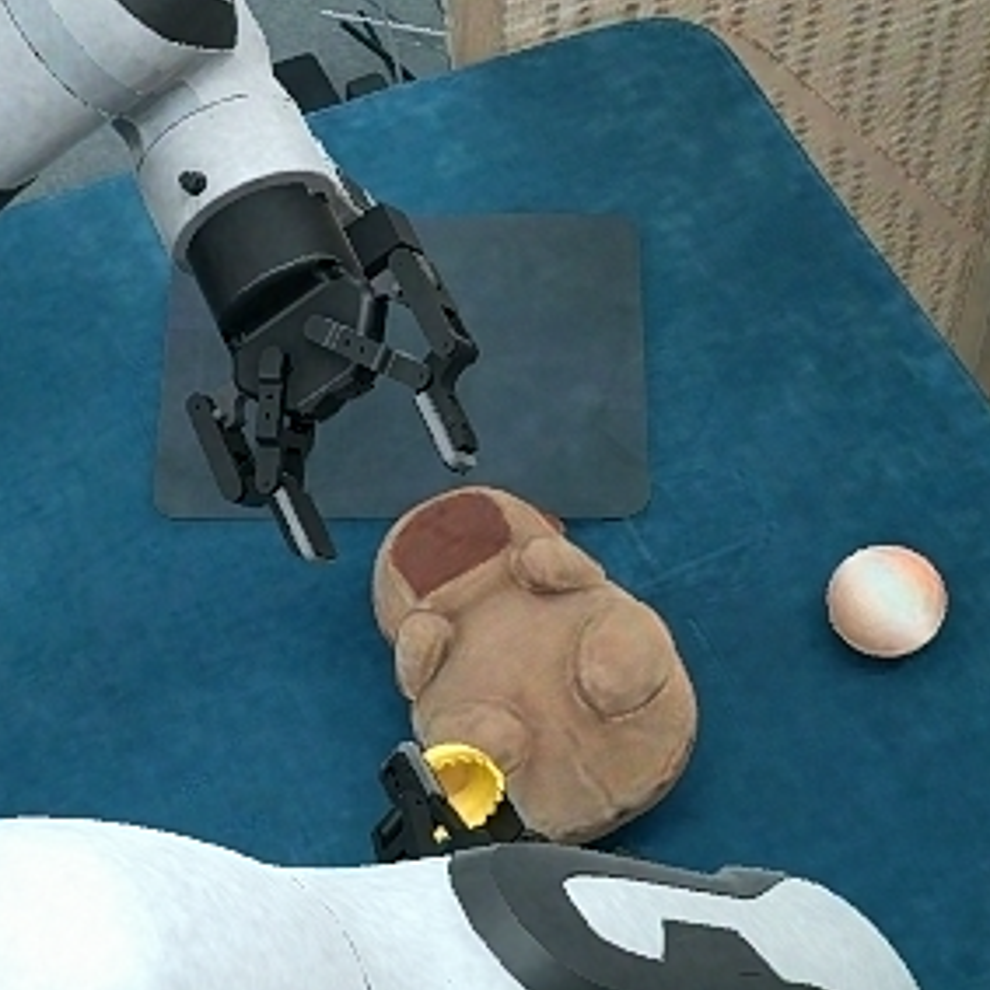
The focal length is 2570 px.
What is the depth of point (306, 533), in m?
1.194
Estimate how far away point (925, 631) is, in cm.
138.7
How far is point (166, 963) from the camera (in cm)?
58.0
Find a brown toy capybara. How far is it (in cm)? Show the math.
Location: (592, 701)
Edge pixels: (388, 535), (661, 798)
Size in pixels = sqrt((661 - 388)**2 + (798 - 535)**2) = 379 px
Real size ~ 19.9 cm
Distance = focal length * real size / size in pixels = 2570 * 19.9 / 379 = 134.9 cm
